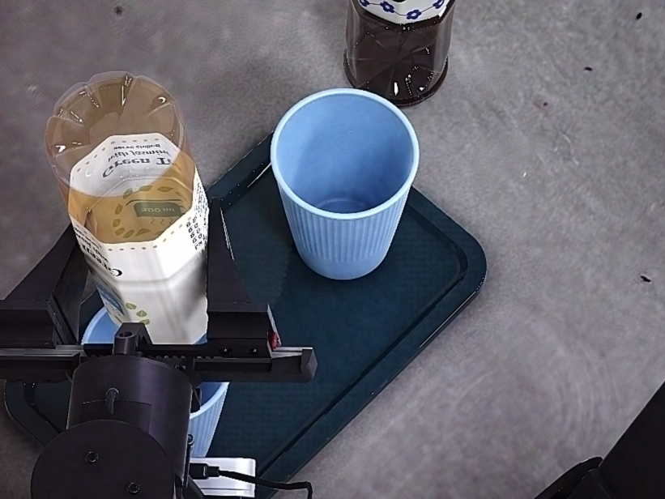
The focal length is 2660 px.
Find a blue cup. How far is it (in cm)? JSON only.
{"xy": [340, 162], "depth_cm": 155.5}
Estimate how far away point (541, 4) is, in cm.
166.5
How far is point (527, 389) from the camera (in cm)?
154.7
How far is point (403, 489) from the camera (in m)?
1.515
